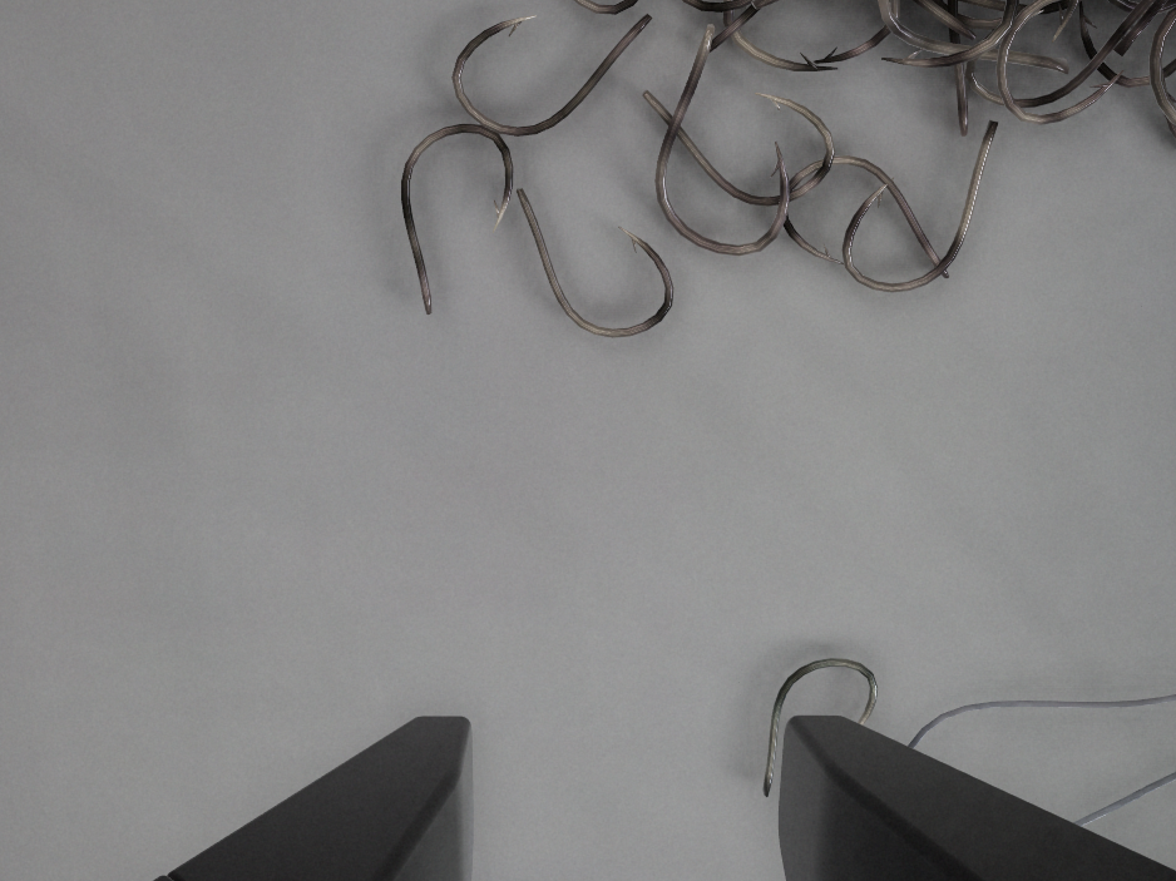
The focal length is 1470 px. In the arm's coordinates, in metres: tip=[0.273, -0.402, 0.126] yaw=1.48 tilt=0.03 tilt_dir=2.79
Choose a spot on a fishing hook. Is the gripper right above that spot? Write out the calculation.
Fishing hook: pixel (979, 49)
Spot straight below the gripper: (603, 564)
Offset right in the picture ≈ 0.028 m
Offset up in the picture ≈ 0.048 m
Picture right, in the arm's axes = (cos(yaw), sin(yaw)) = (cos(1.48), sin(1.48)) = (0.091, 0.996)
Picture up, in the arm's axes = (-sin(yaw), cos(yaw)) = (-0.996, 0.091)
Move = offset right × picture right + offset up × picture up = 0.028 × (0.091, 0.996) + 0.048 × (-0.996, 0.091) = (-0.045, 0.032) m
New position = tip + move = (0.273, -0.402) + (-0.045, 0.032) = (0.228, -0.370) m
Length of the move = √((-0.045)² + 0.032²) = 0.055 m
Lined up (within 0.02 m)? 0.055 ≥ 0.02, so no
